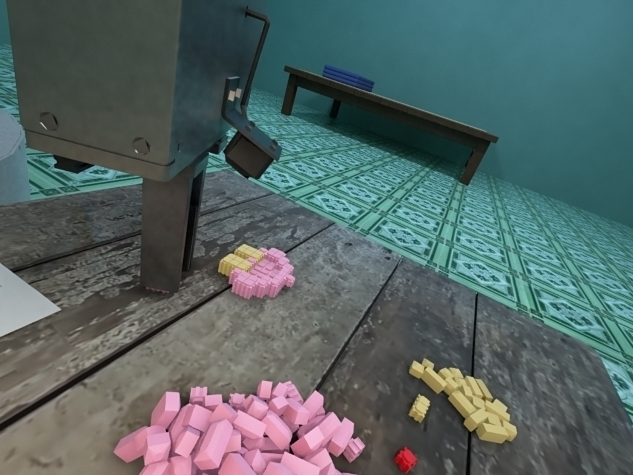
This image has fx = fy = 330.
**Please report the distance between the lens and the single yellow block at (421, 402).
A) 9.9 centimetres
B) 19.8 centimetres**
B)

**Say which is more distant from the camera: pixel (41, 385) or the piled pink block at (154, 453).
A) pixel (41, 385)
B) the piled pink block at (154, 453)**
A)

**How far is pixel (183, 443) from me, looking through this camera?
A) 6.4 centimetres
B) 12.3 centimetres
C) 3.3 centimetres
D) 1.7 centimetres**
B)

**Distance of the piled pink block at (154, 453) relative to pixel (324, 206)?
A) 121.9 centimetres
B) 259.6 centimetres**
A)

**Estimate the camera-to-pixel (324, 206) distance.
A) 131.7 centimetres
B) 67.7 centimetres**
A)

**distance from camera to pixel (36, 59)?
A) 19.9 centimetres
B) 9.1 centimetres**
B)

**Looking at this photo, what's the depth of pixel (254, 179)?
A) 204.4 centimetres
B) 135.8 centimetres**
B)

